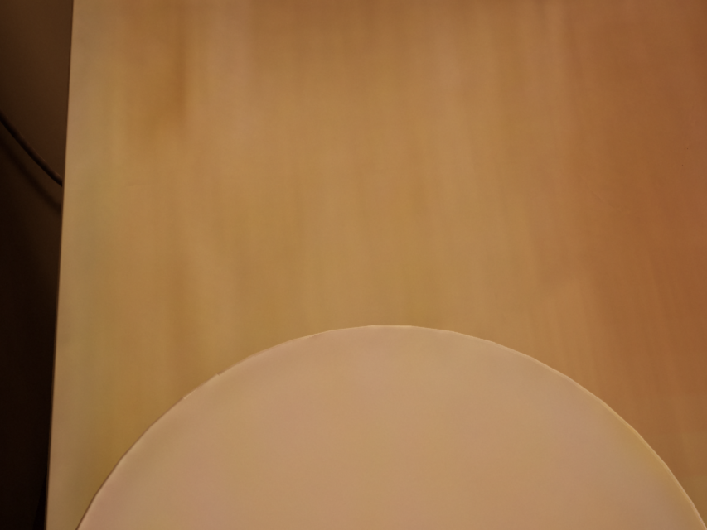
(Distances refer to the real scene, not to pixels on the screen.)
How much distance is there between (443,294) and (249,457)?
0.405 ft

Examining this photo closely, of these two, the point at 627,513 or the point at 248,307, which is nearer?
the point at 627,513

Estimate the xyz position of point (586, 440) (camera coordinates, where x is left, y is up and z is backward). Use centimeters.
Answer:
(-2.5, -1.9, -10.4)

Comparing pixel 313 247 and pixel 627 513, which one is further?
pixel 313 247

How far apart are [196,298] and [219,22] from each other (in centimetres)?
8.0

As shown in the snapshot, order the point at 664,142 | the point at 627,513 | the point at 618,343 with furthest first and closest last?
the point at 664,142
the point at 618,343
the point at 627,513

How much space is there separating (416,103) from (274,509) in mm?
160

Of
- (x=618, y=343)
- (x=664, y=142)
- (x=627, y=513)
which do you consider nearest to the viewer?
(x=627, y=513)

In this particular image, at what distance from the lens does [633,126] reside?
0.242m

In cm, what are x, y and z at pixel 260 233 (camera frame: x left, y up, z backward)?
(2.2, 0.8, -23.0)

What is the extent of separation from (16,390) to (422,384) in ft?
2.487

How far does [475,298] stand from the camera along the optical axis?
0.729 ft

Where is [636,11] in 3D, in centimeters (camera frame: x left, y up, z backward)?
(-7.6, 6.8, -25.8)

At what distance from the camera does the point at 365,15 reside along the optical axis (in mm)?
258

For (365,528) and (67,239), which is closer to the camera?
(365,528)

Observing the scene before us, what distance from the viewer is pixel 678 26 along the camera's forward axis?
0.255 meters

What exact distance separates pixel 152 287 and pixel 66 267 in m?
0.021

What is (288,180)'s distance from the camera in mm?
236

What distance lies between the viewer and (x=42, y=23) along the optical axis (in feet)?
2.604

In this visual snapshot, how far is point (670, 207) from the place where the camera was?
23.2cm

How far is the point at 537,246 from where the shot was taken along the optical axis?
0.228 meters

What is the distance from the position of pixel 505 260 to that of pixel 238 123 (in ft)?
0.246

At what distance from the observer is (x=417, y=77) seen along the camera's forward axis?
24.9cm
